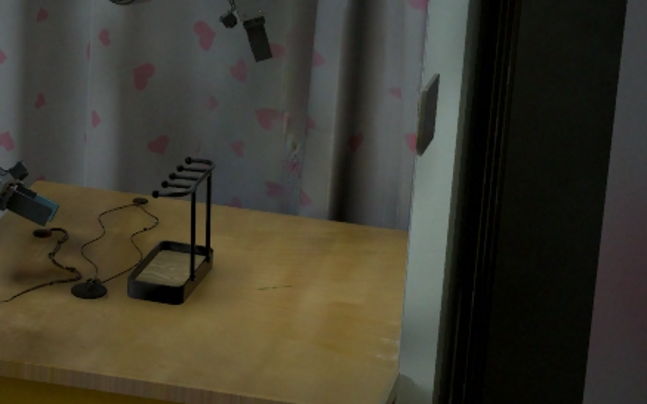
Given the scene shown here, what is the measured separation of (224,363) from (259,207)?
0.795m

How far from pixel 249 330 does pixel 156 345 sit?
0.550 ft

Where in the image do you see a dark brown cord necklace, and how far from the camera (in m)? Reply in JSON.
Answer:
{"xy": [46, 234], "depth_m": 4.656}

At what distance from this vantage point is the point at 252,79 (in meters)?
4.887

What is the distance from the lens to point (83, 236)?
4679mm

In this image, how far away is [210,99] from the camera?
196.28 inches

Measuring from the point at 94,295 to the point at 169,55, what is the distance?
2.333ft

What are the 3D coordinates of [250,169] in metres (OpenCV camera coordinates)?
(-0.133, -0.060, 4.947)

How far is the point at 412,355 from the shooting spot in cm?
421.0

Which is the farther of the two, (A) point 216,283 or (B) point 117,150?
(B) point 117,150

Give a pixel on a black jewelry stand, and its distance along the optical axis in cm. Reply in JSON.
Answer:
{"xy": [175, 281], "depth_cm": 446.8}

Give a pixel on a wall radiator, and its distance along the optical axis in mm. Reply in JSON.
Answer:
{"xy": [452, 321], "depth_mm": 4367}

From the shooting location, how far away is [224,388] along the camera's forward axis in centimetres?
411.8

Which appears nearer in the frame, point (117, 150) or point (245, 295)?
point (245, 295)

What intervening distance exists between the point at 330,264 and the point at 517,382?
719mm

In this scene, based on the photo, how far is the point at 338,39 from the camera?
475.6cm

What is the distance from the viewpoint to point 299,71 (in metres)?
4.897

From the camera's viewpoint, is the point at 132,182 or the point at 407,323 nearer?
the point at 407,323

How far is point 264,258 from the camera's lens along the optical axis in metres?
4.639

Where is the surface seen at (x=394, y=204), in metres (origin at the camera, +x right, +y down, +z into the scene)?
(0.129, 0.005, 4.903)
